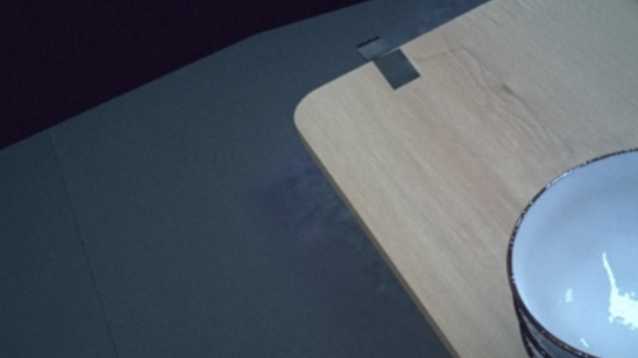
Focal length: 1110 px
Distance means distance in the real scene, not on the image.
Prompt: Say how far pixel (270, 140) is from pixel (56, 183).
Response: 0.37 meters

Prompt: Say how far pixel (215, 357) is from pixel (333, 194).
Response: 0.31 meters

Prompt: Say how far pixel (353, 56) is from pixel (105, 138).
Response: 0.44 meters

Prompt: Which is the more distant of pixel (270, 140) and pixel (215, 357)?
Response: pixel (270, 140)

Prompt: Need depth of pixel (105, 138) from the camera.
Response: 1.86 meters

